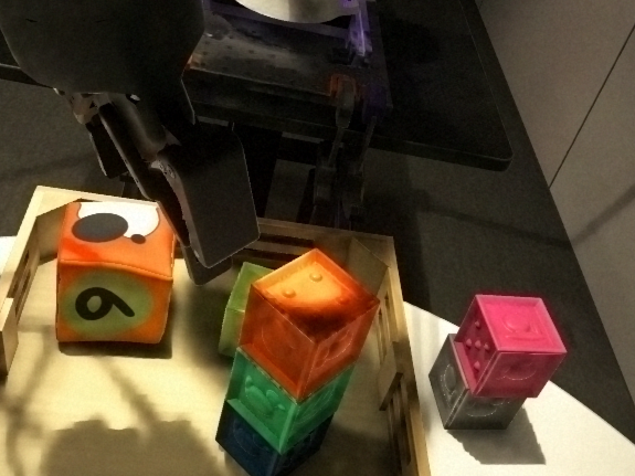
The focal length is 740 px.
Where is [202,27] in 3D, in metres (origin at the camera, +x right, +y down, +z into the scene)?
(-0.044, -0.081, 0.289)

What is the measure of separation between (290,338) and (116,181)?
1539mm

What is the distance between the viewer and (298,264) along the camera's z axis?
435 millimetres

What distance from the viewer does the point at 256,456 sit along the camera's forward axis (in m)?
0.494

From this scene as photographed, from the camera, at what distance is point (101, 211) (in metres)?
0.551

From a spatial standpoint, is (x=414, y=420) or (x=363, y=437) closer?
(x=414, y=420)

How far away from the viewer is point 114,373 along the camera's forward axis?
0.541 meters

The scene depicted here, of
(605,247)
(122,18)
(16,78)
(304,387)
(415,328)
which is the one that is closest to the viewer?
(122,18)

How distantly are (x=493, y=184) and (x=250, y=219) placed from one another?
1994mm

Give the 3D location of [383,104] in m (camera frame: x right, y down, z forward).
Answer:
(0.069, -0.138, 0.772)

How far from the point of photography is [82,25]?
250 millimetres

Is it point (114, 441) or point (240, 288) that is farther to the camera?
point (240, 288)

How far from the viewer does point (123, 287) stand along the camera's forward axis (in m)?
0.523

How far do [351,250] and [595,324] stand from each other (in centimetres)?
138.5

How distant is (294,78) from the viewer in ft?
2.766

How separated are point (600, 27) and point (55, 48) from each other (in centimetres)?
210.2

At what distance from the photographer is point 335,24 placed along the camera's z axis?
3.046 ft
